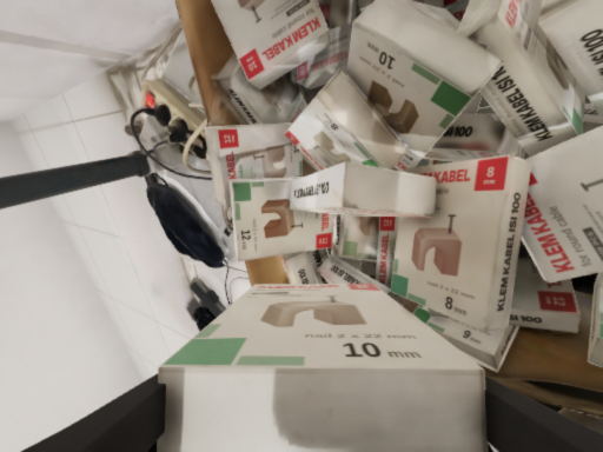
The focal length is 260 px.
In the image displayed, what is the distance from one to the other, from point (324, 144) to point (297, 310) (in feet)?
0.43

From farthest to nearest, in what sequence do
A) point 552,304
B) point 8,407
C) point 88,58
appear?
point 8,407 > point 88,58 > point 552,304

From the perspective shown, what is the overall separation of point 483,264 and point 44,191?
0.44 m

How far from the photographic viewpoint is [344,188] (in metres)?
0.13

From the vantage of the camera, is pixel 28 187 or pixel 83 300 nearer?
pixel 28 187

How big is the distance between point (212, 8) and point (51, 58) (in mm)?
528

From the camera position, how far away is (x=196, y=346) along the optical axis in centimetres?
6.1

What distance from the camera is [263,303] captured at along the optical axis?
0.326ft

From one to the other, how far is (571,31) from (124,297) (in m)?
1.51

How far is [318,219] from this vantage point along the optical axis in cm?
23.4

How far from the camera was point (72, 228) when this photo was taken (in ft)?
3.97

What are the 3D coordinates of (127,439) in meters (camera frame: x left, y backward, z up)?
(0.028, -0.041, -0.035)

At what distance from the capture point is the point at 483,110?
25.1 centimetres

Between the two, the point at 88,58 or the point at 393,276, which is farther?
the point at 88,58

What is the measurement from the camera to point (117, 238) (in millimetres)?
978

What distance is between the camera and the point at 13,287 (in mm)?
1140

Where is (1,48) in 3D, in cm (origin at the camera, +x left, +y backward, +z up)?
(51.5, -43.9, 30.5)
